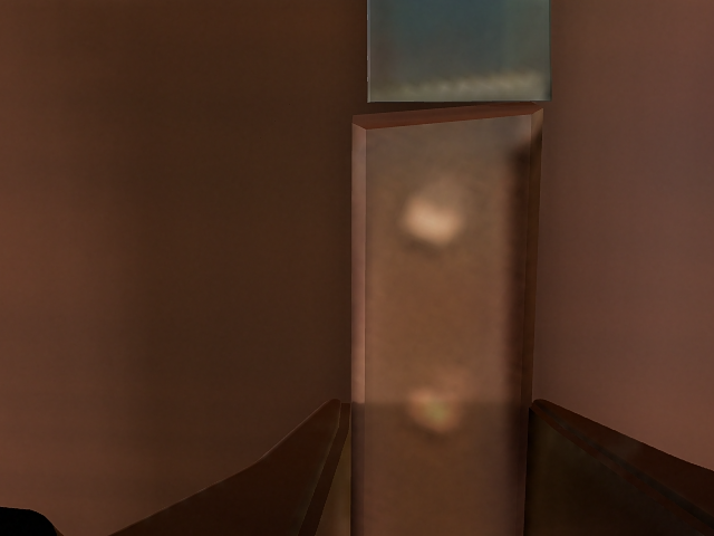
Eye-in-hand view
How far off is point (519,38) from whoever took this picture? Tell me briefly. Answer: Measured from the camera, point (519,38) is 10.4 centimeters away.
What is the depth value of point (369,117)? Tell me briefly. Answer: The camera is separated from point (369,117) by 10.7 centimeters.
Give me the depth of point (179,530). Tell me briefly. Answer: The z-distance from the camera to point (179,530) is 5.8 centimeters.
In this picture, how far from the camera is point (623,453)? Tell me briefly. Answer: Seen from the camera, point (623,453) lies at a depth of 8.1 centimeters.
How far from the camera would you say point (259,496) is? Tell me briefly. Answer: Seen from the camera, point (259,496) lies at a depth of 6.7 centimeters.
